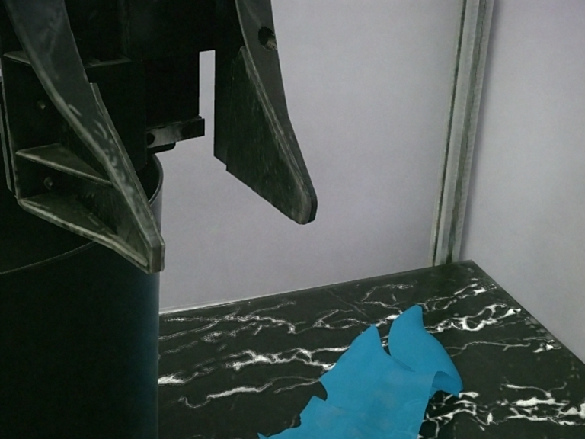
1. Is the camera more than 0.28 m away from the crumpled blue sheet at (x=388, y=399)?
Yep.
2. What depth would a depth sensor at the camera report for point (x=262, y=424)? Use a full sentence.
Point (x=262, y=424) appears at a camera distance of 0.658 m.
3. Would point (x=289, y=240) be farther from the viewpoint than point (x=465, y=341)?
Yep.
4. Determine the distance from point (x=456, y=201) to the crumpled blue sheet at (x=388, y=399). Use a full sentence.
The 3D distance between point (x=456, y=201) and the crumpled blue sheet at (x=388, y=399) comes to 0.337 m.
5. what depth is point (x=335, y=322) at
Use a full sentence.
Point (x=335, y=322) has a depth from the camera of 0.799 m.
6. Is point (x=456, y=201) in front of point (x=222, y=402), as seen from the camera?
Nope.
7. Find the real distance, not the image one, between point (x=262, y=424) and point (x=335, y=322). Use a full sentence.
The estimated distance from point (x=335, y=322) to point (x=262, y=424) is 0.175 m.
8. Work out how far point (x=251, y=147) is from the camera's viewpoint. Use a full sentence.
The depth of point (x=251, y=147) is 0.314 m.
